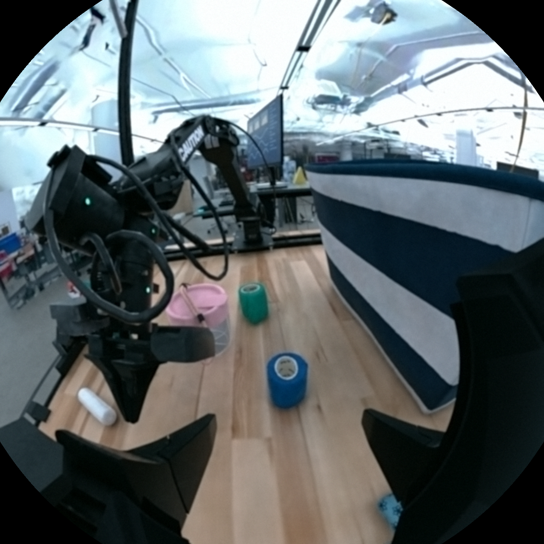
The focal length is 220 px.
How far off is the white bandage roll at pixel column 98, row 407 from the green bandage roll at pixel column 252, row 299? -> 28.9 centimeters
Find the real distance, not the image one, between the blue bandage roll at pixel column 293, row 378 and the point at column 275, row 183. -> 118.3 centimeters
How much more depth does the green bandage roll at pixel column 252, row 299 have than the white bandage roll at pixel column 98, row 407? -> 17.7 centimeters
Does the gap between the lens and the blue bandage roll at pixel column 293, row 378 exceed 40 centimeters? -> nope
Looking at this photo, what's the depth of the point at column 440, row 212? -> 10.3 centimeters
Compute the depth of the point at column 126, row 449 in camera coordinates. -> 16.0 centimeters
